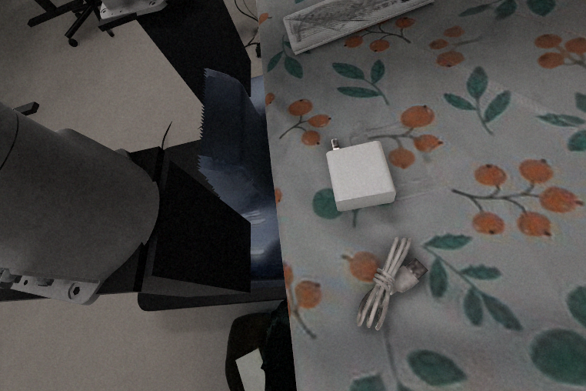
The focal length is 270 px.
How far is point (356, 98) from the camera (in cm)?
30.0
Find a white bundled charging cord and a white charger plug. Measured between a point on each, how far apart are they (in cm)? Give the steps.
White bundled charging cord: at (397, 275), depth ~ 20.8 cm
White charger plug: at (364, 183), depth ~ 22.7 cm
Gap in the image plane ~ 7.2 cm
Depth gap = 22.7 - 20.8 = 1.9 cm
Distance = sqrt(gap in the image plane**2 + depth gap**2) = sqrt(7.2**2 + 1.9**2) = 7.4 cm
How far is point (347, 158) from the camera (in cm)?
24.1
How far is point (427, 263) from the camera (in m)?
0.213
